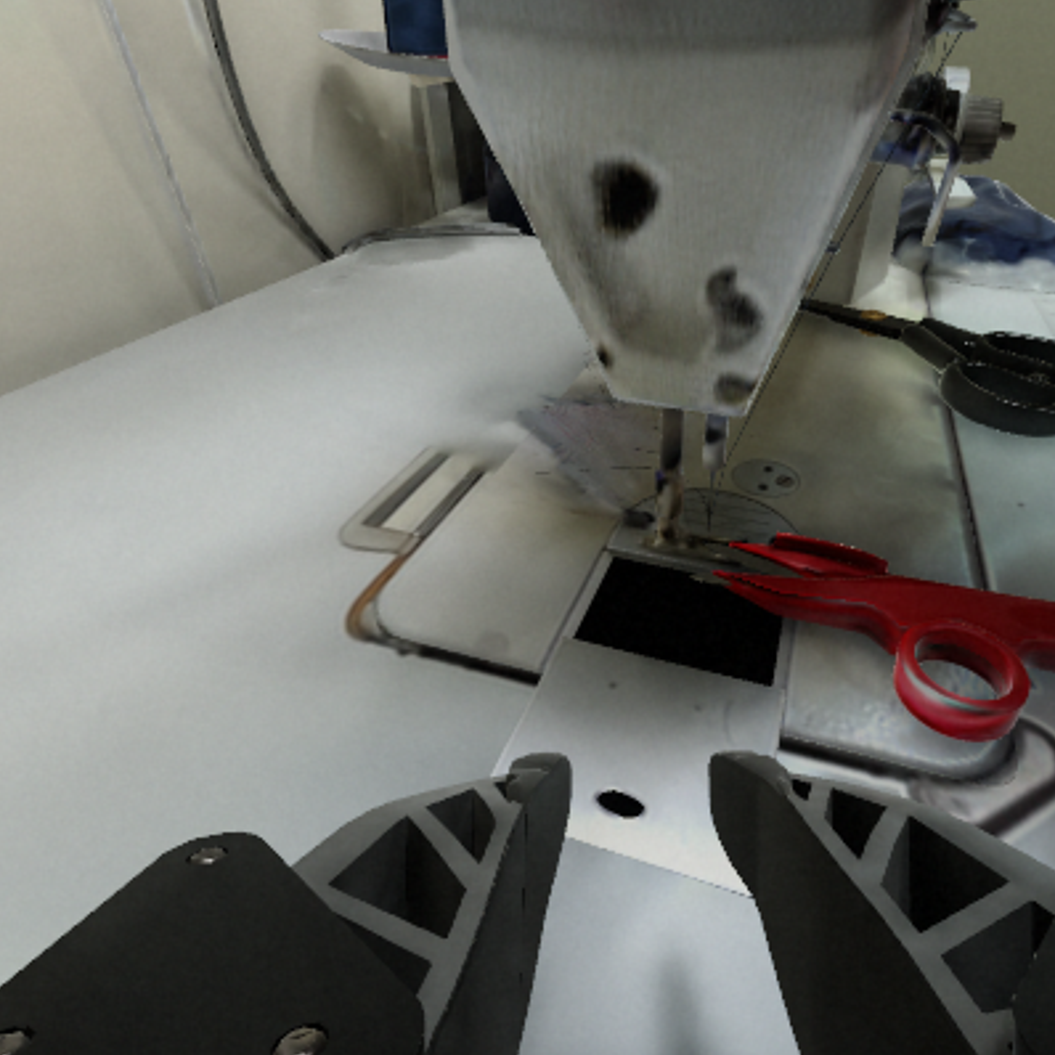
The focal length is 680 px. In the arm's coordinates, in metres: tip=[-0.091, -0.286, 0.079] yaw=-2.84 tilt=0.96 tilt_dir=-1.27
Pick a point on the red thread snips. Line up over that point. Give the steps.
Red thread snips: pixel (921, 621)
Where the gripper would land: (639, 923)
Offset right in the image ≈ 0.077 m
Offset up in the image ≈ 0.068 m
Image right, in the arm's axes = (cos(yaw), sin(yaw)) = (cos(-2.84), sin(-2.84)) = (-0.955, -0.297)
Image up, in the arm's axes = (-sin(yaw), cos(yaw)) = (0.297, -0.955)
Move = offset right × image right + offset up × image up = 0.077 × (-0.955, -0.297) + 0.068 × (0.297, -0.955) = (-0.053, -0.088) m
Goal = tip + move = (-0.091, -0.286) + (-0.053, -0.088) = (-0.144, -0.374) m
Length of the move = √((-0.053)² + (-0.088)²) = 0.103 m
Lined up already (within 0.02 m)? 0.103 ≥ 0.02, so no
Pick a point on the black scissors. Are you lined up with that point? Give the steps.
Black scissors: pixel (1024, 388)
Where the gripper would land: (639, 923)
Offset right in the image ≈ 0.179 m
Offset up in the image ≈ 0.214 m
Image right, in the arm's axes = (cos(yaw), sin(yaw)) = (cos(-2.84), sin(-2.84)) = (-0.955, -0.297)
Image up, in the arm's axes = (-sin(yaw), cos(yaw)) = (0.297, -0.955)
Move = offset right × image right + offset up × image up = 0.179 × (-0.955, -0.297) + 0.214 × (0.297, -0.955) = (-0.107, -0.258) m
Goal = tip + move = (-0.091, -0.286) + (-0.107, -0.258) = (-0.198, -0.544) m
Length of the move = √((-0.107)² + (-0.258)²) = 0.279 m
Lined up (within 0.02 m)? 0.279 ≥ 0.02, so no
